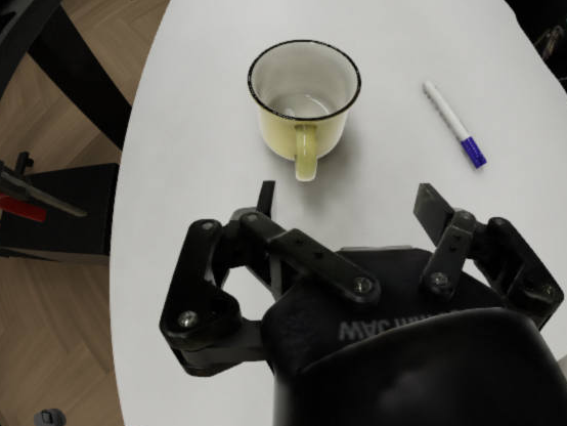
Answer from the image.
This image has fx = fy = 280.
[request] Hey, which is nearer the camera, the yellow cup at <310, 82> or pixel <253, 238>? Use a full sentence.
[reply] Comparing how far the yellow cup at <310, 82> and pixel <253, 238> are from the camera, the nearer is pixel <253, 238>.
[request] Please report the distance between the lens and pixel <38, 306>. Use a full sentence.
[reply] Pixel <38, 306> is at a depth of 91.6 centimeters.
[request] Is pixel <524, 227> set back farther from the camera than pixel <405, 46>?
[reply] No
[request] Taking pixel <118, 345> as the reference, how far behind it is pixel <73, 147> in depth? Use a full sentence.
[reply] The front-to-back separation from pixel <118, 345> back to pixel <73, 147> is 88.1 centimeters.
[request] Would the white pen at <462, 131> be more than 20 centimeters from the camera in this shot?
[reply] Yes
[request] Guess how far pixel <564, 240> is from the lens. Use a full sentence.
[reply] Pixel <564, 240> appears at a camera distance of 25.2 centimeters.
